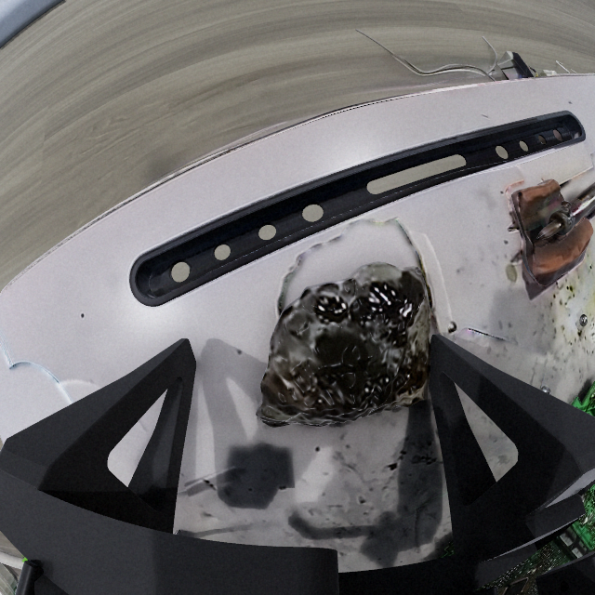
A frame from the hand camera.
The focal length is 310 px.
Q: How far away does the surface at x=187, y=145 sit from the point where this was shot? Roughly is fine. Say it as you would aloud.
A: Thirty-nine centimetres.
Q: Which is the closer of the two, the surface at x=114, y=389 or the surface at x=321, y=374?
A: The surface at x=114, y=389.
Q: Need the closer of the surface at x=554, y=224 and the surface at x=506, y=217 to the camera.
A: The surface at x=554, y=224.
